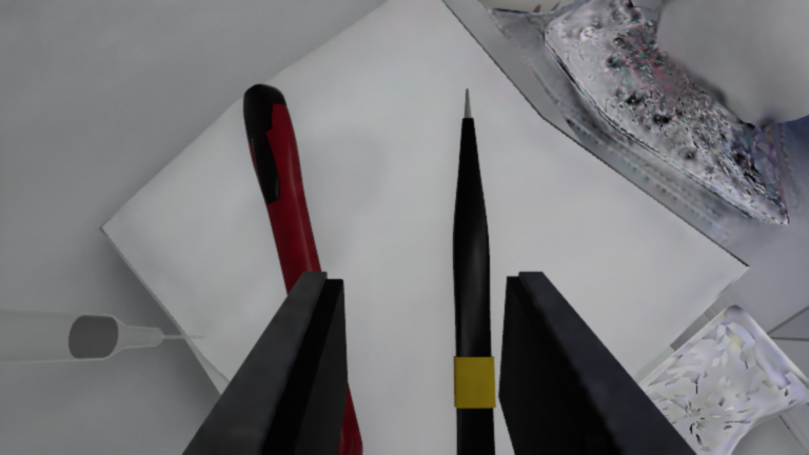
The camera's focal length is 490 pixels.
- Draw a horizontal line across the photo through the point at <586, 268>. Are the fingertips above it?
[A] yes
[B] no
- B
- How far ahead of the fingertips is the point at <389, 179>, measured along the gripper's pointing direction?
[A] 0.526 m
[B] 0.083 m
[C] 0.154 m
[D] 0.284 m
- B
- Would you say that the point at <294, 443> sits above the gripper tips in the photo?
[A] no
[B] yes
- A
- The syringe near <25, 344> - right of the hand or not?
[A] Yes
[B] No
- B
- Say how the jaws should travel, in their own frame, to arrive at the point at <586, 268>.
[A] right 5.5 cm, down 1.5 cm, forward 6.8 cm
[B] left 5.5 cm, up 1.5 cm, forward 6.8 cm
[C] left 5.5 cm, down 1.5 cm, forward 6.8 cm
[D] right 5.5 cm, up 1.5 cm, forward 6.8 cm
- A
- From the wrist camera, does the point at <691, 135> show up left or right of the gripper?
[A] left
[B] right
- B
